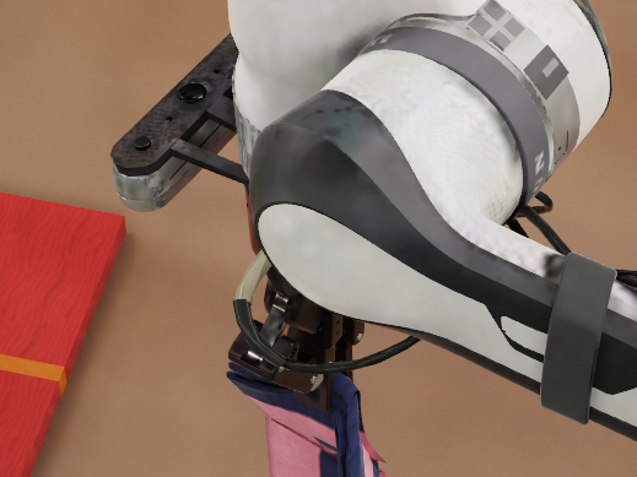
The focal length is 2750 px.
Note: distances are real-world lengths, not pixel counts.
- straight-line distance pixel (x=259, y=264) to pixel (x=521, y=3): 0.20 m
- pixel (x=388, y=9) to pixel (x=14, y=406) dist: 0.92 m
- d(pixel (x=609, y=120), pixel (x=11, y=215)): 0.49 m
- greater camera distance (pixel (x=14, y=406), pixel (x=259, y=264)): pixel (x=14, y=406)
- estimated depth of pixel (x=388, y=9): 1.19 m
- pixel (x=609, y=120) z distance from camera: 2.25 m
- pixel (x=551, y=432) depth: 2.05 m
